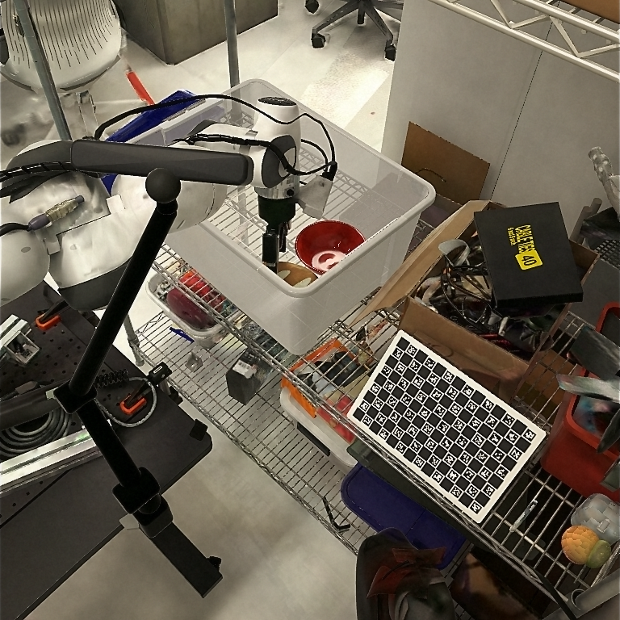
[request] What's the camera-distance offset of the black box at pixel (525,277) beyond the spot at (63,273), in cm? Answer in JSON.
[reply] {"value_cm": 28.3}
[request] What's the camera-distance offset of the spot at (133,353) beyond the checkered calibration board at pixel (465,425), in cm? Answer in JSON.
[reply] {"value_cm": 96.0}
[request] distance from camera to the spot at (97,492), in cm? Answer in JSON.
[reply] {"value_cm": 103.5}
[request] Please determine how far apart the checkered calibration board at pixel (465,425) and the spot at (97,492) are. Give it in cm. Answer in JSON.
[reply] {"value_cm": 62.9}
[request] Let me know whether the spot at (284,188) is farther from the camera than 50 cm. Answer in JSON.
[reply] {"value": true}
[request] how much further back is the spot at (16,345) compared to the spot at (39,201)
Give it in cm. Answer in JSON.
[reply] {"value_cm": 43.9}
[request] I want to know how far the spot at (178,459) is from the camera. Give it in cm. Answer in JSON.
[reply] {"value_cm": 107.3}
